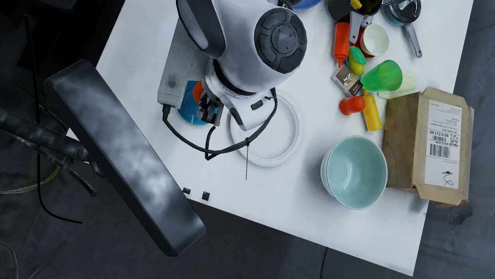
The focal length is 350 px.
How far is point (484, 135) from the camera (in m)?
1.152
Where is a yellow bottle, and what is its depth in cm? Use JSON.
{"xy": [374, 124], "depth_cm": 88.7}
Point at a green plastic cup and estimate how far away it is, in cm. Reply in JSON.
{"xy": [379, 81], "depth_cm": 84.0}
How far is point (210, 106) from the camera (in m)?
0.610
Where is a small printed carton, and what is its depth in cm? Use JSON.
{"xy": [349, 85], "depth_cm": 88.1}
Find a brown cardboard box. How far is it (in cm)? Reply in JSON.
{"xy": [432, 130], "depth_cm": 84.8}
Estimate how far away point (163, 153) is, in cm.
72.2
